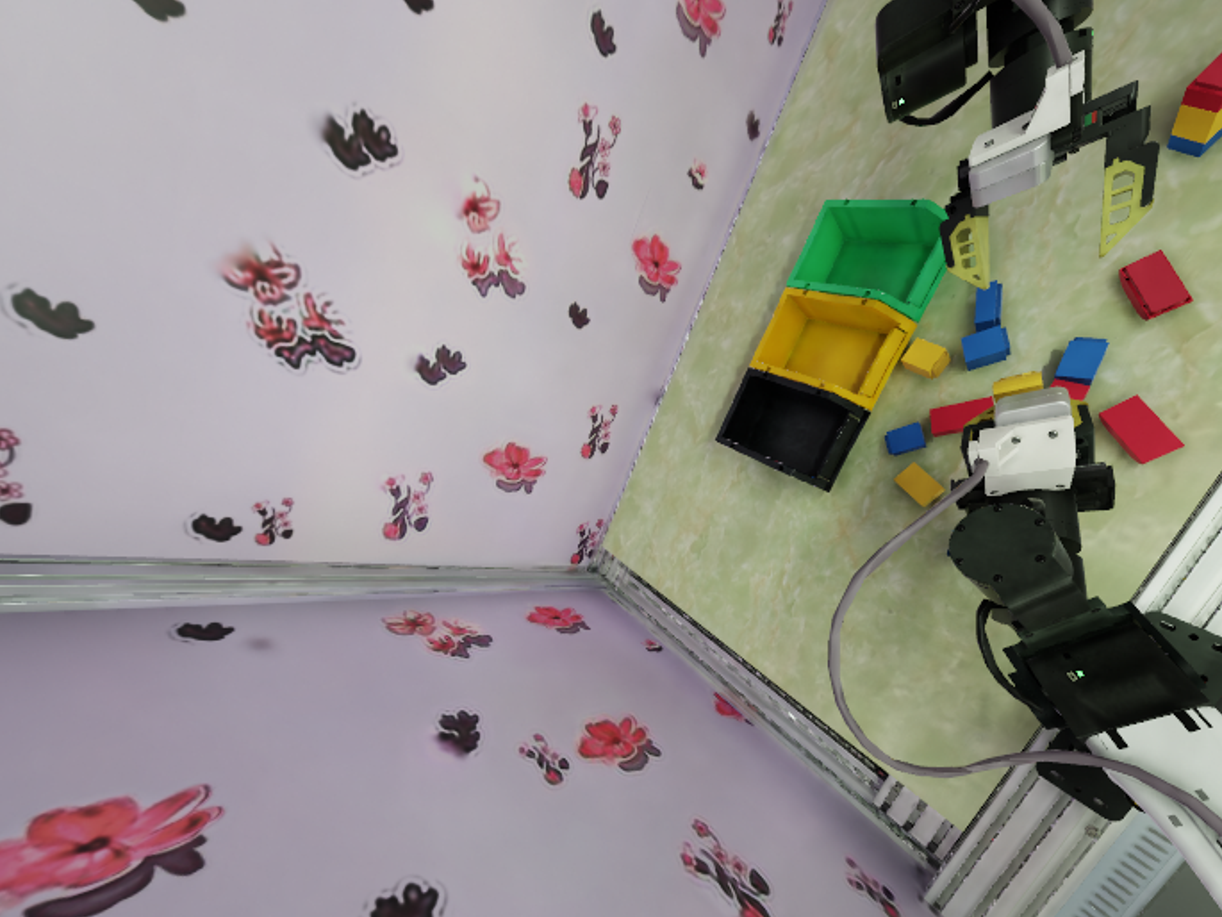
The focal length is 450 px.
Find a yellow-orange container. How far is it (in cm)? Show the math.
Pixel: (828, 359)
Endpoints: (772, 318), (895, 363)
Apparent span = √((895 - 772)² + (363 - 318)²) = 131 px
Actual span ≈ 18.1 cm
Distance = focal length × actual span / apparent span = 450 × 18.1 / 131 = 62.2 cm
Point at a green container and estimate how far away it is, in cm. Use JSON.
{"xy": [892, 239], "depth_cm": 63.1}
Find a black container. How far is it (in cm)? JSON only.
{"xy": [764, 413], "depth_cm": 73.8}
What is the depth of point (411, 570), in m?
0.709
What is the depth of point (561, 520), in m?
0.889
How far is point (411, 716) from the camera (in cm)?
49.0
